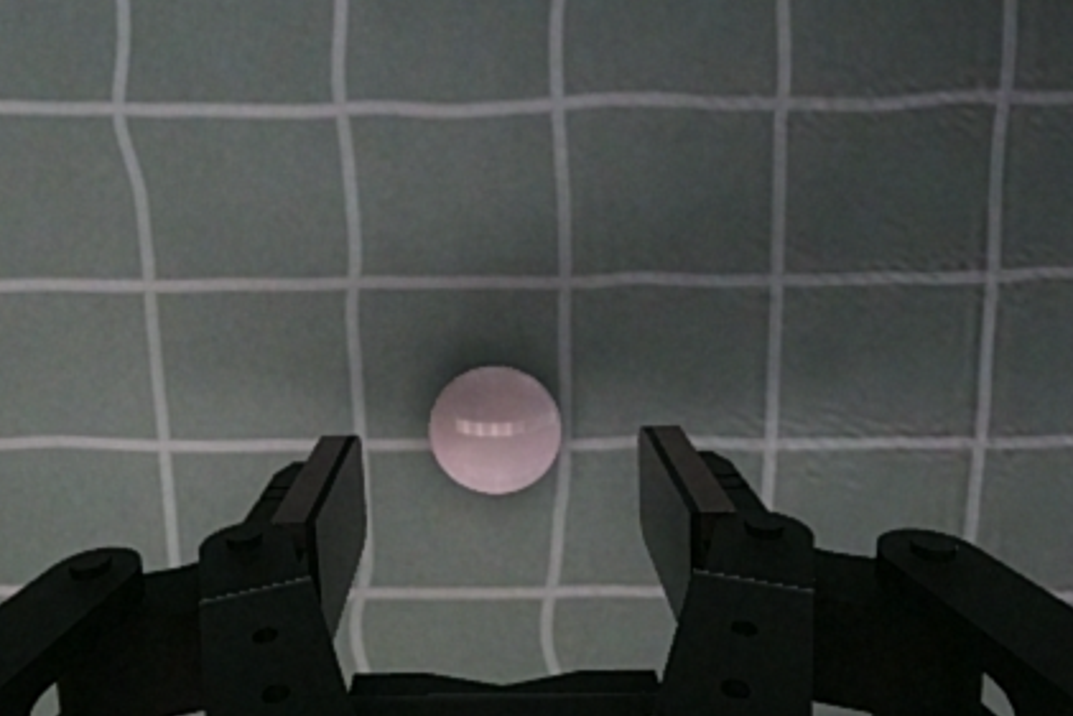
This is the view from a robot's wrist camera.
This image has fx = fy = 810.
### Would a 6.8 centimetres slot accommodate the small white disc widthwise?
yes

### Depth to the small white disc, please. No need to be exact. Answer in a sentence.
From the viewpoint of this photo, the small white disc is 18 centimetres away.

